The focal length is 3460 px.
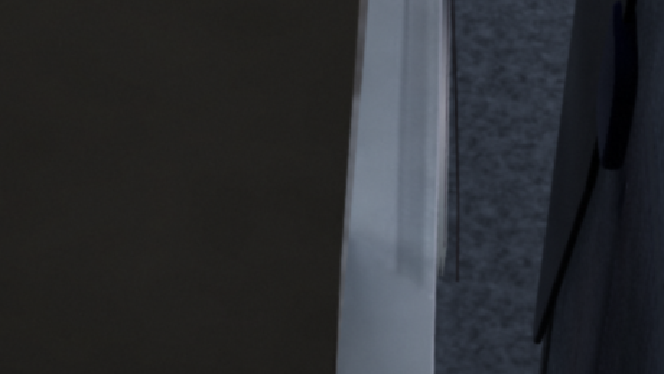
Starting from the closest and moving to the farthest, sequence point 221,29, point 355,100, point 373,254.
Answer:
point 221,29
point 355,100
point 373,254

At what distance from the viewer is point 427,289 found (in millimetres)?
1117

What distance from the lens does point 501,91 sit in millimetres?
2136

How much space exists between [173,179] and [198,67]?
45mm

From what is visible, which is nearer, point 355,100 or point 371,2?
point 355,100

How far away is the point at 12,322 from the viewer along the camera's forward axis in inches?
41.54

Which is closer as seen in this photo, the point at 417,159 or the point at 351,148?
the point at 351,148

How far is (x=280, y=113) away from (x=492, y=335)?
1006 millimetres

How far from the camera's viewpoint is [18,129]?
999 millimetres

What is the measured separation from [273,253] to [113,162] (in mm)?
59

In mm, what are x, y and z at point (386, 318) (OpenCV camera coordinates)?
(17, 42, 1107)

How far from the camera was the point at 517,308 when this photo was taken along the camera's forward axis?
6.572 feet

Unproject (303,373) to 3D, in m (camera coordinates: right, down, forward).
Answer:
(-0.009, 0.057, 1.068)

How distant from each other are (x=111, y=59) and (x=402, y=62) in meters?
0.23

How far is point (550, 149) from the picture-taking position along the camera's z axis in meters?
2.10

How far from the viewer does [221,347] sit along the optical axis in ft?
3.48

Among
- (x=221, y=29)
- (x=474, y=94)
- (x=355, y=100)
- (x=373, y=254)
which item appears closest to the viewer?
(x=221, y=29)

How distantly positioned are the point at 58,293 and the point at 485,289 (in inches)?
38.68

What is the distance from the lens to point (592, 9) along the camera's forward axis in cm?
145.6

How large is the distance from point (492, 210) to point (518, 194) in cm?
2.2

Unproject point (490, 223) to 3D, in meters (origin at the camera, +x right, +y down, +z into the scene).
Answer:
(0.094, 0.021, 2.052)

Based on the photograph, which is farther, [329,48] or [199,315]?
[199,315]

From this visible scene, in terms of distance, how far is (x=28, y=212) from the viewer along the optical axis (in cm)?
102.2
